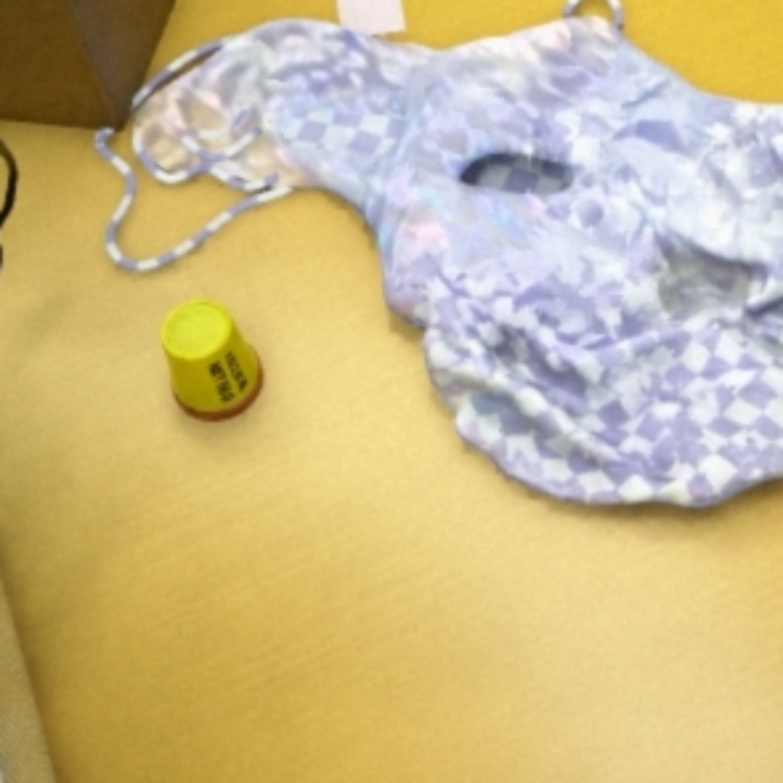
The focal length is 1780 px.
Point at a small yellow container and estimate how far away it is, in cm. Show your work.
Pixel: (205, 370)
Edge pixels: (191, 301), (226, 408)
Apparent size = √((226 − 191)² + (408 − 301)²) = 113 px
Physical size ≈ 6.2 cm
Distance = focal length × physical size / apparent size = 1780 × 6.2 / 113 = 97.7 cm
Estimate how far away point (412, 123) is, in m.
1.062
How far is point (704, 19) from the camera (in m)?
1.137
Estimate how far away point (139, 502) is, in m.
0.948
